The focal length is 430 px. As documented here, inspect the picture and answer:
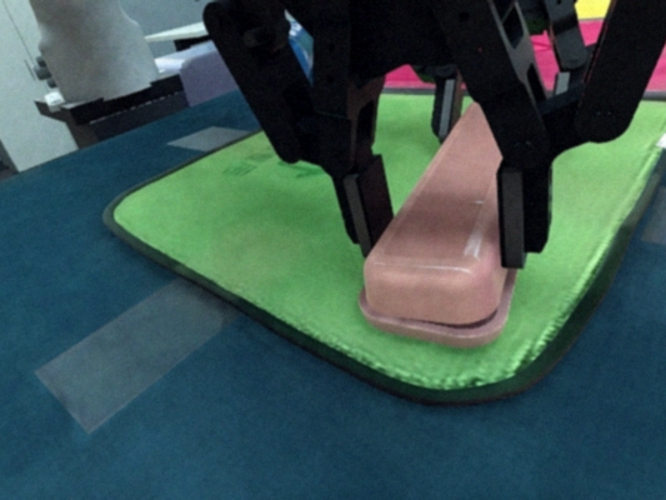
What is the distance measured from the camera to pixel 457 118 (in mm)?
277

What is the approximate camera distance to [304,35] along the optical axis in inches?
20.46

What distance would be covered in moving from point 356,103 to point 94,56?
0.588 meters

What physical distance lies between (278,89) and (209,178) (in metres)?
0.178

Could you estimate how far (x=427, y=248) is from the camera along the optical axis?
147 millimetres

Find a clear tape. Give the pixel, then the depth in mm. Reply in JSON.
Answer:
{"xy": [126, 348], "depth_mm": 176}

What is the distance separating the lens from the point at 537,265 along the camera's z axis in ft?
0.571

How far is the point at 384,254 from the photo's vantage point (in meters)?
0.151

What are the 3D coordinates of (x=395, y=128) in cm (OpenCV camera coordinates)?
(4.8, -9.5, 33.7)

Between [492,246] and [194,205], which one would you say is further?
[194,205]

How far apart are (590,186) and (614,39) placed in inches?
5.27

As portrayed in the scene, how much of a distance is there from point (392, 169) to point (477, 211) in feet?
0.396

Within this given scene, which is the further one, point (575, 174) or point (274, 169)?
point (274, 169)

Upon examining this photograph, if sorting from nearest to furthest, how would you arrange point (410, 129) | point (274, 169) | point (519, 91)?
point (519, 91)
point (274, 169)
point (410, 129)

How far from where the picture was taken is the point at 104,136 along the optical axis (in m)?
0.597

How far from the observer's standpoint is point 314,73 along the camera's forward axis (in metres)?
0.132

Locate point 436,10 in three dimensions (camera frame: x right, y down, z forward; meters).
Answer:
(0.026, -0.060, 0.108)

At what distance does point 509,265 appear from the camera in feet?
0.483
